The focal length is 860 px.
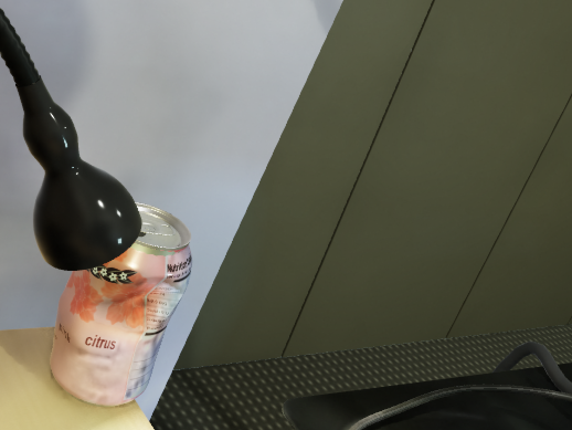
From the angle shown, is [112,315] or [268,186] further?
[268,186]

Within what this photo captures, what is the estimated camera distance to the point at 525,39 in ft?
6.39

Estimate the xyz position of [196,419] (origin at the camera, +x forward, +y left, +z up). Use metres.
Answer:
(1.799, 0.188, -0.426)

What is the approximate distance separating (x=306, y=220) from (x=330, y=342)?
42.8 cm

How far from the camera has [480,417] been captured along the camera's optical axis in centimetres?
75.5

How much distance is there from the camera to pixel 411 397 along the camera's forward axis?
0.74 m

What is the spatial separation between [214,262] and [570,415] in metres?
0.54

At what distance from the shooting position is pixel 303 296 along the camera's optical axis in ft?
6.56

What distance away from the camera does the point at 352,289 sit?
2091 mm

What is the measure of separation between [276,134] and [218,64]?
0.15 metres

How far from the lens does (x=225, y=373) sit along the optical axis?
6.497 feet

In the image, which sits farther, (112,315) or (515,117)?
(515,117)

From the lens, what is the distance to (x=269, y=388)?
1.99m

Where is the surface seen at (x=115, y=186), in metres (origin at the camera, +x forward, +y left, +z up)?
(0.259, 0.052, 0.009)

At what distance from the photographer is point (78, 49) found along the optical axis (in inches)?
35.33

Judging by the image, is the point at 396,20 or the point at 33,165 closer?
the point at 33,165
